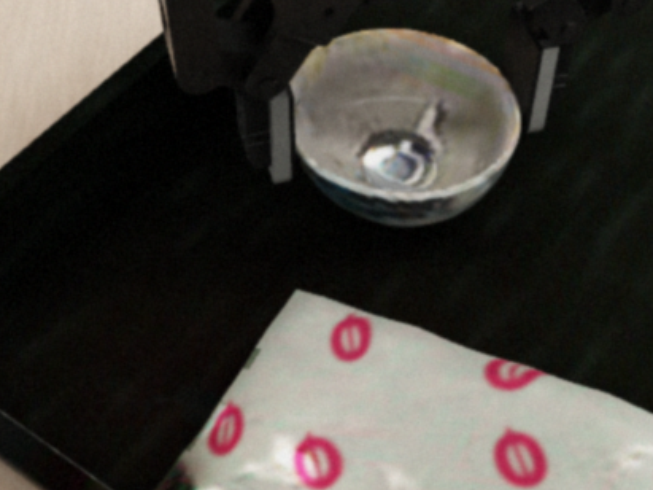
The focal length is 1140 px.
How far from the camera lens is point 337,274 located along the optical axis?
0.361m

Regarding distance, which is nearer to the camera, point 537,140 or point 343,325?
point 343,325

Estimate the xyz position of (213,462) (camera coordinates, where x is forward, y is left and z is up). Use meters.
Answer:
(0.279, 0.027, -0.053)

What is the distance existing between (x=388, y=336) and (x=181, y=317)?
8.2 centimetres

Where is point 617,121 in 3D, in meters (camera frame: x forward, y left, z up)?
(0.402, -0.103, 0.044)

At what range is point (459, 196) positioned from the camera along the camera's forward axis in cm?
33.4

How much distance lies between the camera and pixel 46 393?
336 millimetres

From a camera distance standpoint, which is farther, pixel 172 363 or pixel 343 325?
pixel 172 363

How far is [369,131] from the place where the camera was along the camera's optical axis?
14.81 inches

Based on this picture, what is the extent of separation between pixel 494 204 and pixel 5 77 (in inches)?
7.48

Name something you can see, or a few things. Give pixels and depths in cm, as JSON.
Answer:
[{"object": "small grey bowl", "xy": [431, 110], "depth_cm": 37.8}]

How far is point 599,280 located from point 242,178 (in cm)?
12.3

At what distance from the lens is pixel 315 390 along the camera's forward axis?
28.7cm

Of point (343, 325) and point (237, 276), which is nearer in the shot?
point (343, 325)

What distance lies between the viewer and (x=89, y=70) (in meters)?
0.432

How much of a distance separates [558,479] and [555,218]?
0.128 m

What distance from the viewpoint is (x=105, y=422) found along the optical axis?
1.081ft

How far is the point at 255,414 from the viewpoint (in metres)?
0.286
